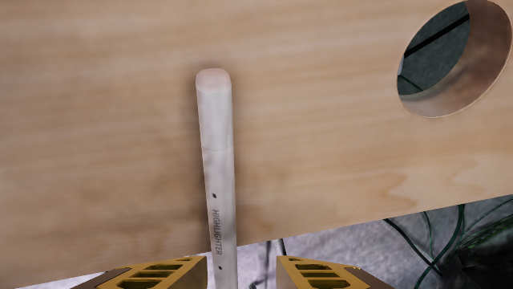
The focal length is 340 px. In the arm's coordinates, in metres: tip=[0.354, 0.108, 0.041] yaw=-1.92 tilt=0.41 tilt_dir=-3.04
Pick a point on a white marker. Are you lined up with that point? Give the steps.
White marker: at (223, 216)
Spot straight below the gripper: (235, 234)
Gap right in the image ≈ -0.005 m
Gap up in the image ≈ 0.015 m
Image right, in the arm's axes = (cos(yaw), sin(yaw)) = (cos(-1.92), sin(-1.92)) = (-0.342, -0.940)
Image up, in the arm's axes = (-sin(yaw), cos(yaw)) = (0.940, -0.342)
Move = gap right × image right + gap up × image up = -0.005 × (-0.342, -0.940) + 0.015 × (0.940, -0.342) = (0.016, 0.000) m
New position = tip + move = (0.354, 0.108) + (0.016, 0.000) = (0.370, 0.108) m
Length of the move = √(0.016² + 0.000²) = 0.016 m
Lined up (within 0.02 m)? 0.016 < 0.02, so yes
